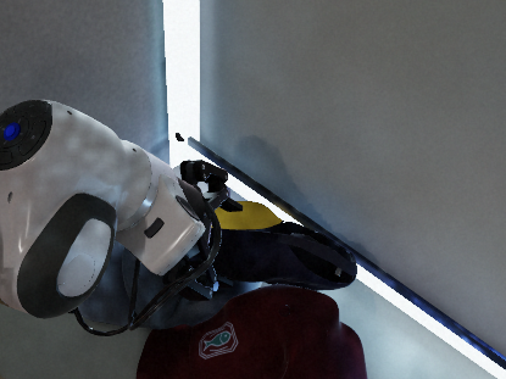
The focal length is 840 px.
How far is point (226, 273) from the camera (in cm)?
102.4
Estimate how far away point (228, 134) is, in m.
1.20
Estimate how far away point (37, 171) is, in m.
0.68
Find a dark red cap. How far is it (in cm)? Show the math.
Pixel: (292, 352)
Edge pixels: (141, 355), (366, 369)
Size in the image = sqrt((366 - 141)^2 + (369 - 355)^2) = 225 px
Real size: about 27.3 cm
Distance = focal length * real size / size in the image = 840 * 27.3 / 225 = 101.9 cm
